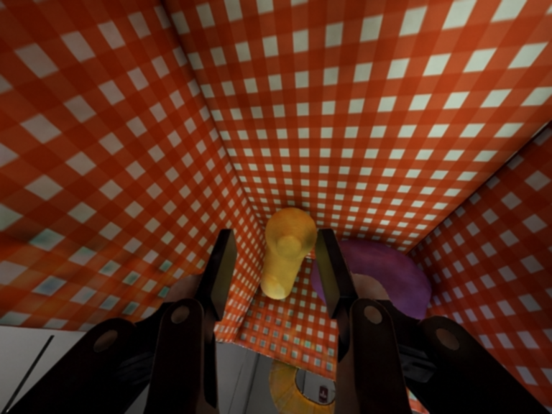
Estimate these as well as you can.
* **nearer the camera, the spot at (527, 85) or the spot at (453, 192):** spot at (527, 85)
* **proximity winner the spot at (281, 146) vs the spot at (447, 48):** spot at (447, 48)
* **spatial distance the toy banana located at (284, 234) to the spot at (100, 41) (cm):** 9
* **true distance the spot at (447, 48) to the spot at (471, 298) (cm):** 11
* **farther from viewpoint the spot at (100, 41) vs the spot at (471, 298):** spot at (471, 298)
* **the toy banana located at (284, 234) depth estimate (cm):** 8
